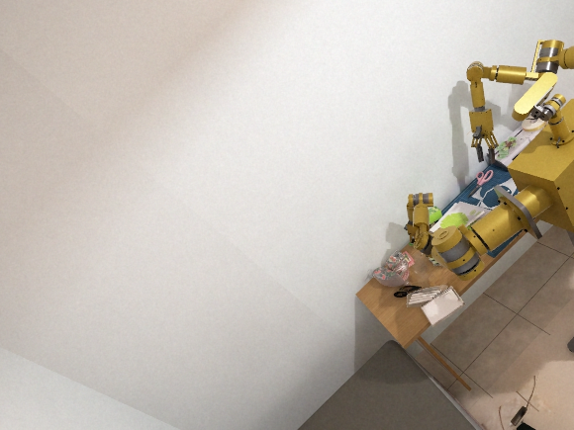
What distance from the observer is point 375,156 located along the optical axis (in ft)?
6.70

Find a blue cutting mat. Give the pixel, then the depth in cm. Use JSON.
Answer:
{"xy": [498, 179], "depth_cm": 216.2}

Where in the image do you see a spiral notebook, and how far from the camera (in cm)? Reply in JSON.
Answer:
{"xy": [450, 299], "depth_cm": 187.8}

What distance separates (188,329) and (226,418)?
630 mm

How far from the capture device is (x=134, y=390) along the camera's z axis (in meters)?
2.08

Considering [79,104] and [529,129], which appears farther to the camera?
[529,129]

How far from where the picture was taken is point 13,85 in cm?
151.6

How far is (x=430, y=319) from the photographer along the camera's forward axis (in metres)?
1.88

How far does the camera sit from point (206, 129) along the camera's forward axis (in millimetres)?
1757

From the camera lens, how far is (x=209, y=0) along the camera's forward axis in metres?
1.60

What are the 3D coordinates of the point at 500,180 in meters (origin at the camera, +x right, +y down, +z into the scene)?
(1.056, -0.171, 2.149)

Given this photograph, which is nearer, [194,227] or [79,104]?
[79,104]

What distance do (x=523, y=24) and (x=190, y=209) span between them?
67.71 inches

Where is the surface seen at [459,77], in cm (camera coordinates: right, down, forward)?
(79.3, -63.0, 203.1)

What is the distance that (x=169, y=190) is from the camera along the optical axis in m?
1.80

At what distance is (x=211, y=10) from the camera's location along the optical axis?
1614mm

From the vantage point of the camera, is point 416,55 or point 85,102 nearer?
point 85,102

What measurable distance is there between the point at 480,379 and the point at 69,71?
2.35 meters

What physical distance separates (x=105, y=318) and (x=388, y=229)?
4.453 ft
